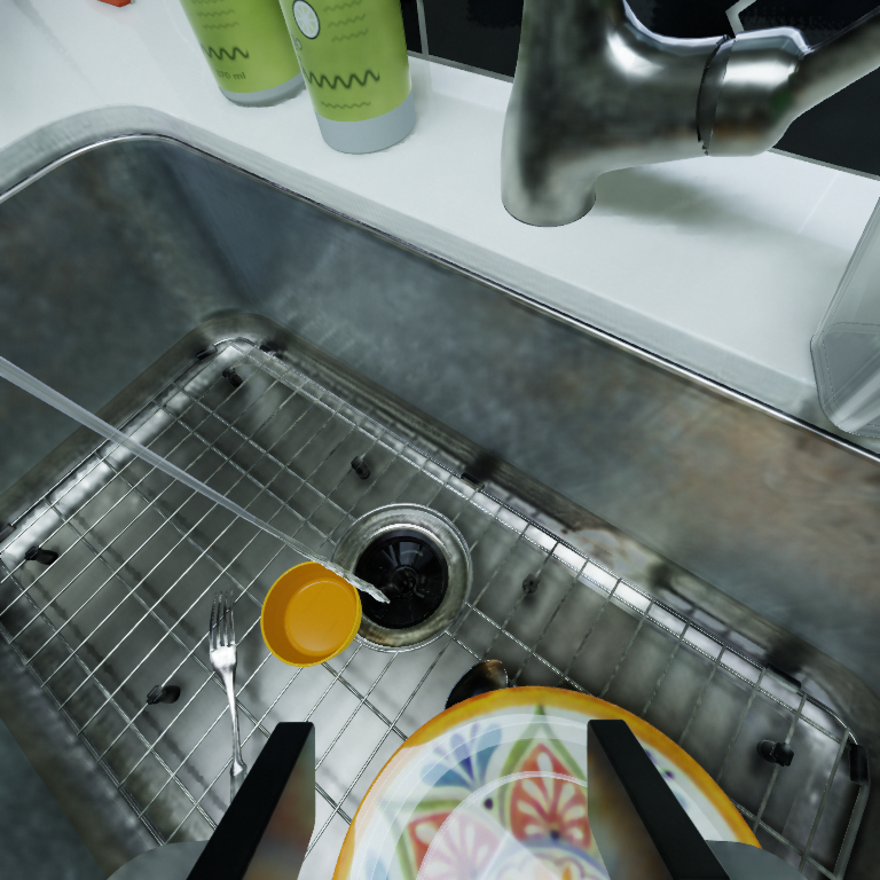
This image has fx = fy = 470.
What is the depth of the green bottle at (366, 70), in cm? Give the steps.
True size: about 6.0 cm
Edges: (303, 79), (409, 65)
Size in the image = sqrt((409 - 303)^2 + (79 - 65)^2) = 107 px
Depth = focal length * true size / size in the image = 470 * 6.0 / 107 = 26.4 cm
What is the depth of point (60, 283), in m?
0.40
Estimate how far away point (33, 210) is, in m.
0.37
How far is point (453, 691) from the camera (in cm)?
33.9
